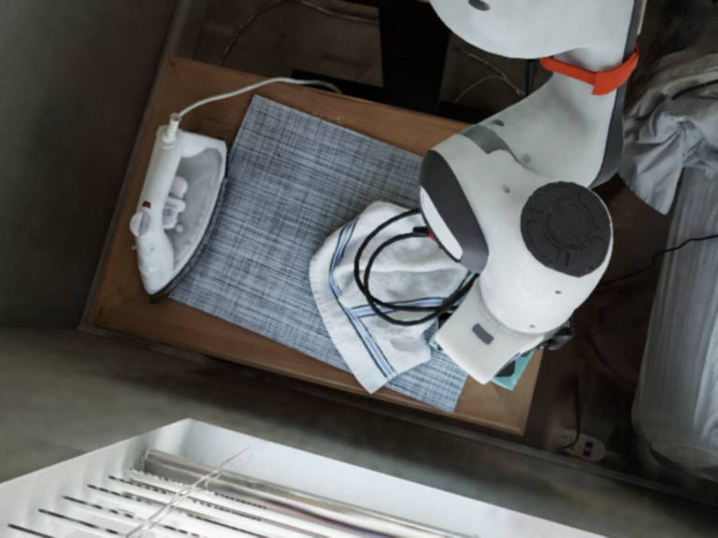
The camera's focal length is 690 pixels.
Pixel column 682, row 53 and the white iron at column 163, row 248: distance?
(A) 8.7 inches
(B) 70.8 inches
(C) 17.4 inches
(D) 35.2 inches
D

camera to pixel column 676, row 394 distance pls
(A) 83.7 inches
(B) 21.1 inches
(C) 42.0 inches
C

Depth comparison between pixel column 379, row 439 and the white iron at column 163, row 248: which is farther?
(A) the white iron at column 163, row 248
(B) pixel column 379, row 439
B

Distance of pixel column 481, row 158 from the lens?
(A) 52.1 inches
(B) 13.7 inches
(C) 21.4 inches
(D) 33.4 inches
C

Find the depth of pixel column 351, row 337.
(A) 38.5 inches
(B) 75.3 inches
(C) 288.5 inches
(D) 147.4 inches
A

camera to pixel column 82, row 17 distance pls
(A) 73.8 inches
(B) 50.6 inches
B

